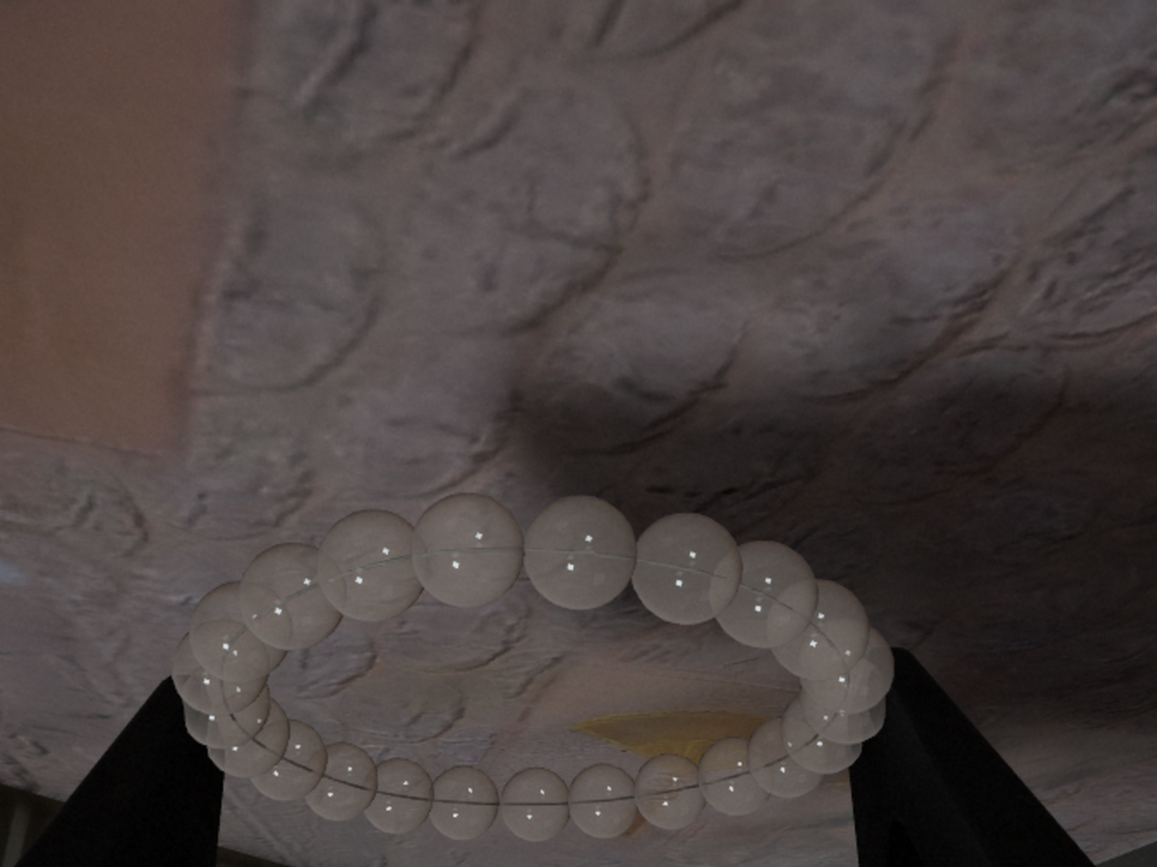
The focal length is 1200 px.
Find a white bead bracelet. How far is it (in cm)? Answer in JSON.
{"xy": [835, 663], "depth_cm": 9.2}
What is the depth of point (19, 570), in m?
0.228
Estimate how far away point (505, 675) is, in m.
0.272
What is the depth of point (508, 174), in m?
0.143
